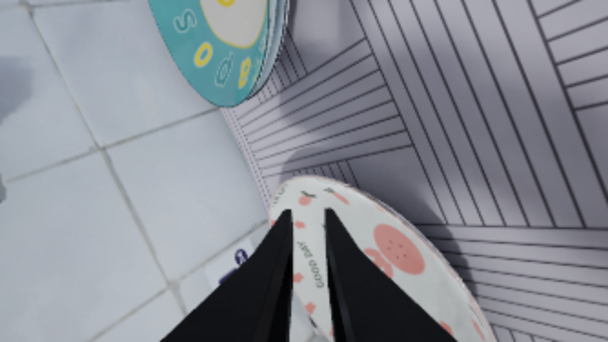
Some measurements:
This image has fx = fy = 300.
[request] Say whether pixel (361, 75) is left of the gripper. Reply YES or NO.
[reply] NO
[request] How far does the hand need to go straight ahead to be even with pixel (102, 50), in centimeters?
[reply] 22.3 cm
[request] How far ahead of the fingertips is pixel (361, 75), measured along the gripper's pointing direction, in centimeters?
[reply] 9.7 cm
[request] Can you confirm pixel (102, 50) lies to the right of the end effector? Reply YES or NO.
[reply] NO
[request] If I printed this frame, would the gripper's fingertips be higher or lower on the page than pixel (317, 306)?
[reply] higher
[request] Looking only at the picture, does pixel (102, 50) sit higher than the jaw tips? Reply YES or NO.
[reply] YES
